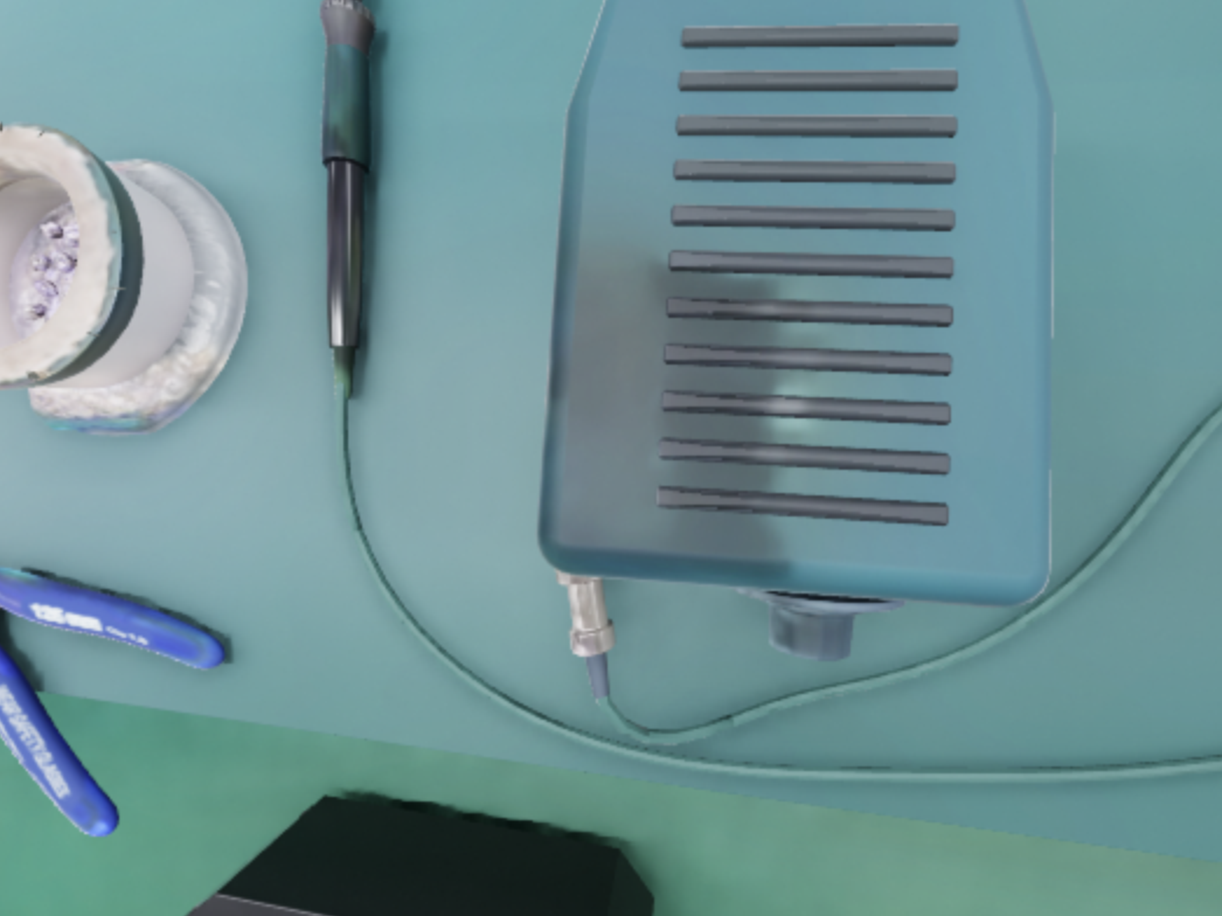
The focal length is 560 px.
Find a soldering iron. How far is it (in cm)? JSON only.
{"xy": [349, 265], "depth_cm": 22.1}
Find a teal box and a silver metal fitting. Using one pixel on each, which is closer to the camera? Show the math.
Teal box: pixel (851, 183), depth ≈ 12.9 cm
Silver metal fitting: pixel (592, 634), depth ≈ 16.7 cm
Comparison: 12.9 < 16.7
Answer: teal box
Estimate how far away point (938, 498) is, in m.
0.122
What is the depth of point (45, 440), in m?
0.241
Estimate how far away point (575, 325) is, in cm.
13.2
